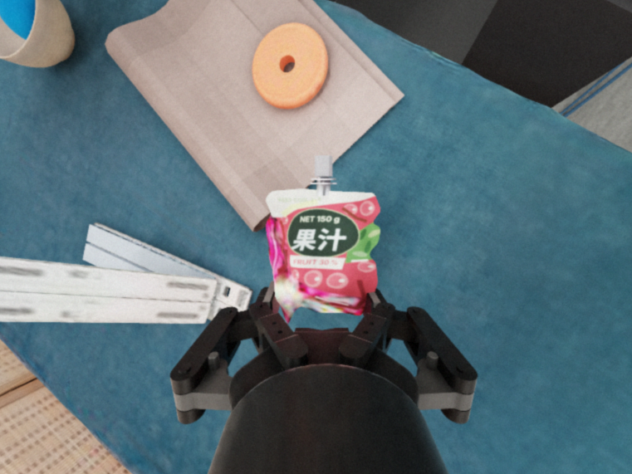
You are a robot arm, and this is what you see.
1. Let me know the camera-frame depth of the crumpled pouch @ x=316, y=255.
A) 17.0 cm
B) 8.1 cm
A) 17.0 cm
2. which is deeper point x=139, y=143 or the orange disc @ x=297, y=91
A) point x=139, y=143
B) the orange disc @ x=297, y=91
A) point x=139, y=143
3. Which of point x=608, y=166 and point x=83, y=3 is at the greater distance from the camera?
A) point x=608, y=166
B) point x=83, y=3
B) point x=83, y=3
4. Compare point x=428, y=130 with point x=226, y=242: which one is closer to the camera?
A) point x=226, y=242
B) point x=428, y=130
B) point x=428, y=130
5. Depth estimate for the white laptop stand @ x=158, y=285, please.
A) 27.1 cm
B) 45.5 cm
A) 27.1 cm
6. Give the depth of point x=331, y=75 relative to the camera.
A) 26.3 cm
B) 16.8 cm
A) 26.3 cm
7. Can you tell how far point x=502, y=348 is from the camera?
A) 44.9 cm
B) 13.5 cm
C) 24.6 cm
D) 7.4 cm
C) 24.6 cm
